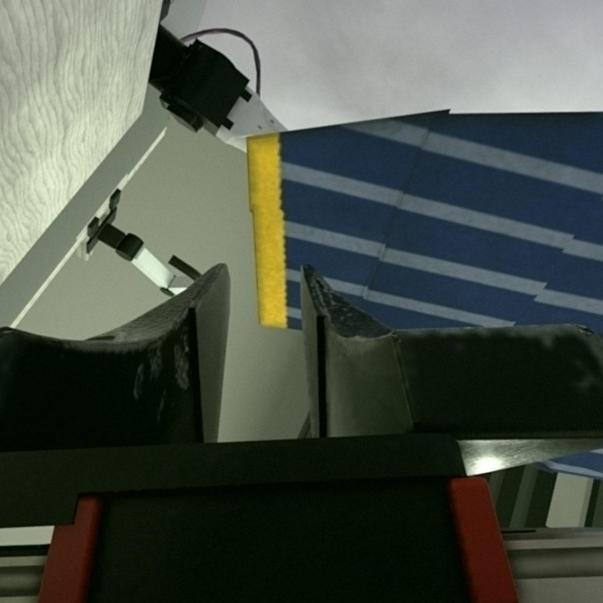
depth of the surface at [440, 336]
3.3cm.

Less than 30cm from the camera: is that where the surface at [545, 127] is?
Yes.

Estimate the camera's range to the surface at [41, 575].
3.0cm.

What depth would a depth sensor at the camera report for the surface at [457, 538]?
2.7cm.

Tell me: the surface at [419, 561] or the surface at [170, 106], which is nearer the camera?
The surface at [419, 561].

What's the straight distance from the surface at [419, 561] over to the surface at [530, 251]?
18.2cm.

